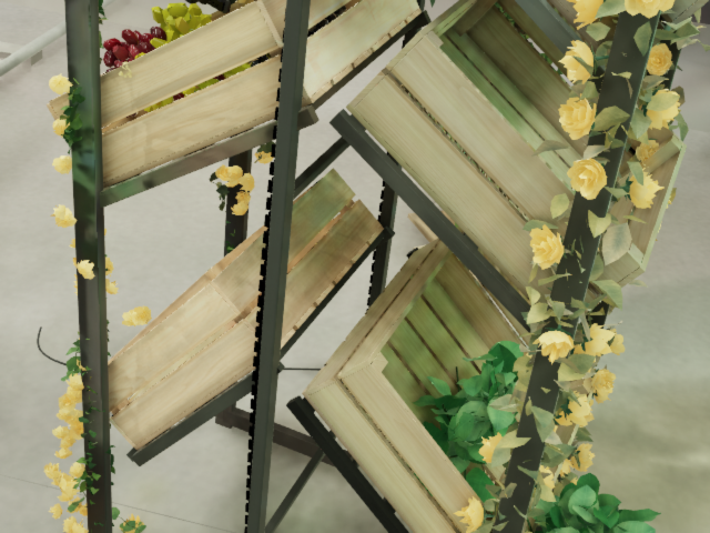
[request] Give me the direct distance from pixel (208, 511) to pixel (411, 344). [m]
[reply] 0.60
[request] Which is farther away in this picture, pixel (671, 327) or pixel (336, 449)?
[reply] pixel (671, 327)
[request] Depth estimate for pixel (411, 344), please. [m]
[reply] 1.74
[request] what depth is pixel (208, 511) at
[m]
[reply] 2.05
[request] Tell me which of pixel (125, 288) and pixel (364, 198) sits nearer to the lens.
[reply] pixel (125, 288)
